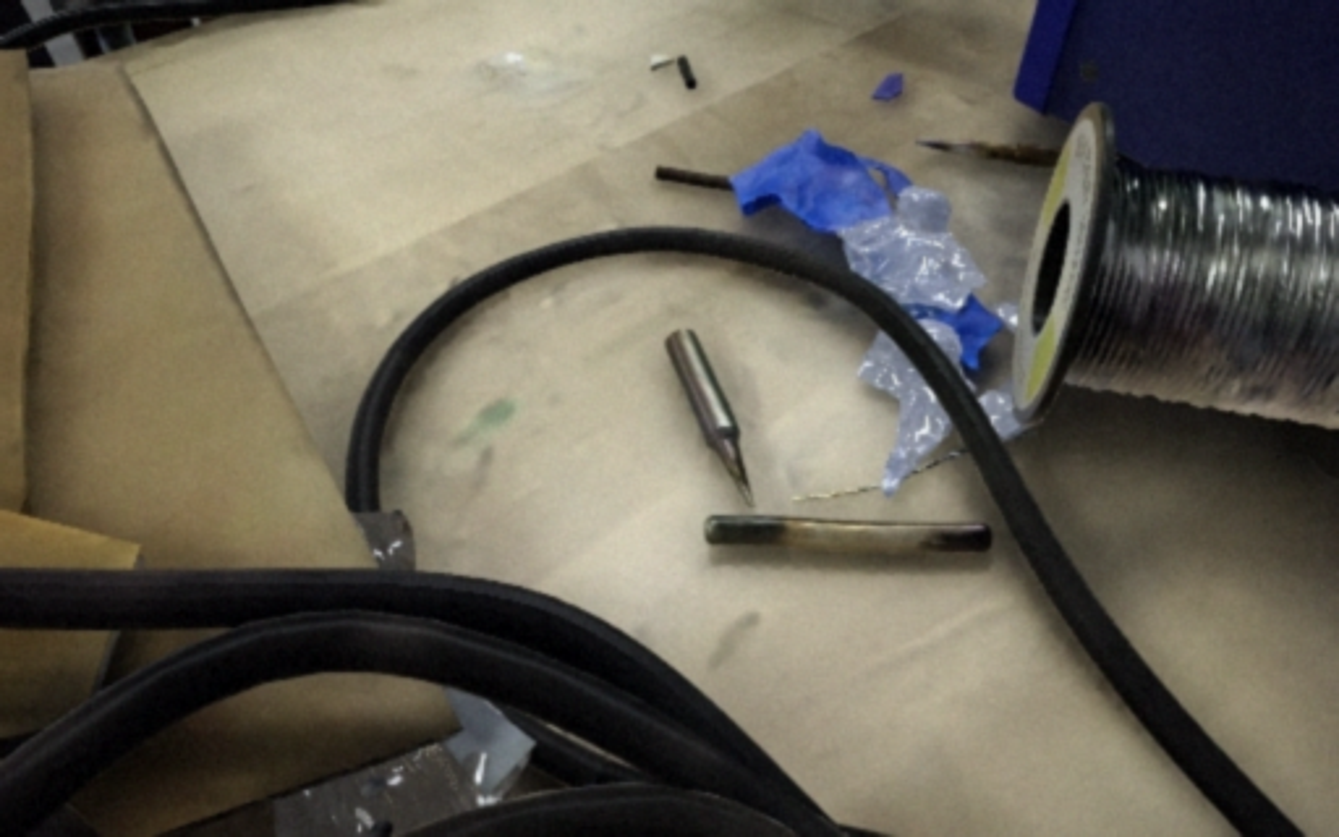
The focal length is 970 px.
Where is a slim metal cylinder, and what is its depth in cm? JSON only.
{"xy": [754, 537], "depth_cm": 15.9}
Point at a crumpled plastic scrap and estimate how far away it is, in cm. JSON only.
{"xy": [877, 239], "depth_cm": 20.3}
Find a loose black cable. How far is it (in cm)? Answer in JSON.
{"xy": [1214, 780], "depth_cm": 13.2}
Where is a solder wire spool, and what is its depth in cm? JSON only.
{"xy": [1165, 268], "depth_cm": 14.7}
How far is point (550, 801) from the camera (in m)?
0.089
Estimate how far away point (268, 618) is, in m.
0.102
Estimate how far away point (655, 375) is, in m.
0.190
